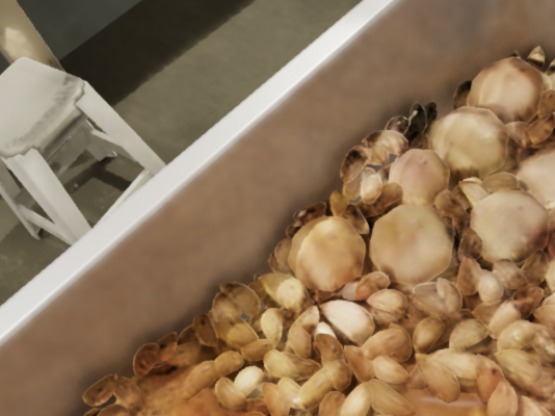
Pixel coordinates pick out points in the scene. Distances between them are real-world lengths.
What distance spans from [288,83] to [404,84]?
95mm

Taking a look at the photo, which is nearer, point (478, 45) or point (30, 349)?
point (30, 349)

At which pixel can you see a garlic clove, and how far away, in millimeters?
(346, 321), 266 millimeters

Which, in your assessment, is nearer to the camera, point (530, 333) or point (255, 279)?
point (530, 333)

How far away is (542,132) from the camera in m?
0.313

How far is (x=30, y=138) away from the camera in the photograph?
3.771 ft

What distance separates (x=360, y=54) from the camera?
0.907 ft

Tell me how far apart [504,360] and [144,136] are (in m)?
1.636

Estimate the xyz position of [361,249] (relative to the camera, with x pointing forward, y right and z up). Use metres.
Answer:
(0.281, 0.047, -0.024)

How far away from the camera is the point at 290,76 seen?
259 mm

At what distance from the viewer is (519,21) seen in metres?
0.346

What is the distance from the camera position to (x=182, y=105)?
179.4 centimetres

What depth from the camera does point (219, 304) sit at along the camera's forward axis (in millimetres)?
271

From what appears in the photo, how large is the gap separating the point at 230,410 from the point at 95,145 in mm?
1557

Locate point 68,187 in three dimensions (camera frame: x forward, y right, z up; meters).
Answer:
(1.678, -0.687, 0.058)

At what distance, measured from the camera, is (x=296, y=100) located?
25.9 cm

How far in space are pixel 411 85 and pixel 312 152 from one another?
0.281 ft

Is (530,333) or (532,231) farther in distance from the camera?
(532,231)
